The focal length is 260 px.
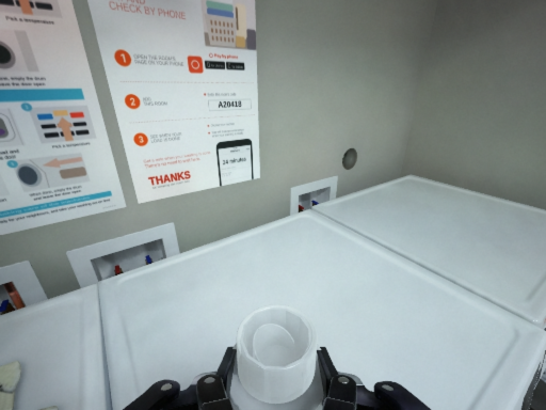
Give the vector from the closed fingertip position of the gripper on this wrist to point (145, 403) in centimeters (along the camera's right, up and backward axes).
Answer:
(-5.5, 2.0, 6.2)

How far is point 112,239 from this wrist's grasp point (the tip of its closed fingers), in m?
0.708

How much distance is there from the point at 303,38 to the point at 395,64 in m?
0.540

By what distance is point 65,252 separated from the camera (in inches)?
26.16

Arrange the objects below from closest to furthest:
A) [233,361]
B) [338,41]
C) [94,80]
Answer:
1. [233,361]
2. [94,80]
3. [338,41]

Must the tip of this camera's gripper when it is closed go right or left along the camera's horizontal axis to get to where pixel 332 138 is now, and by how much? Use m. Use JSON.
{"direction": "right", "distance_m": 0.247}

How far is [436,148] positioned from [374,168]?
32.3 centimetres

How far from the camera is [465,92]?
1153mm

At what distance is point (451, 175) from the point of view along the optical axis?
1280 millimetres

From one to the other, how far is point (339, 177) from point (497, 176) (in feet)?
2.260

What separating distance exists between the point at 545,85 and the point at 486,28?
1.067 ft

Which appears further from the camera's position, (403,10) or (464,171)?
(464,171)

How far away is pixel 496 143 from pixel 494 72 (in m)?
0.293

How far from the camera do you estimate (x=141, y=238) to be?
759 mm

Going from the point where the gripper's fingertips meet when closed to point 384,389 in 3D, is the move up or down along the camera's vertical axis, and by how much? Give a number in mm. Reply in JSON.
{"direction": "up", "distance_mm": 19}

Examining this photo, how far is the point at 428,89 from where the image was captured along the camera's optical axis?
1270 mm

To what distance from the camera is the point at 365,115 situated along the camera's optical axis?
114.2 centimetres

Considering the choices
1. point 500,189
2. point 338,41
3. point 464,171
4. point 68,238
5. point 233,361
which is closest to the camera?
point 233,361

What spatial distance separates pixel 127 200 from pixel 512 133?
1.468 metres

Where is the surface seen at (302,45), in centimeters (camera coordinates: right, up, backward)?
(9.7, 52.7, -84.5)

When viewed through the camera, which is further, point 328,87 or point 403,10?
point 403,10

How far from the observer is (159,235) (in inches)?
30.99

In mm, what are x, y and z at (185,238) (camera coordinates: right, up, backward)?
(-291, -111, -846)

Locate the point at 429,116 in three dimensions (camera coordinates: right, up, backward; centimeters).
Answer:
(79.3, 44.6, -129.7)

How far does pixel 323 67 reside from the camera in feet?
3.034

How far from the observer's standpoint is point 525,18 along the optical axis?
95.4 cm
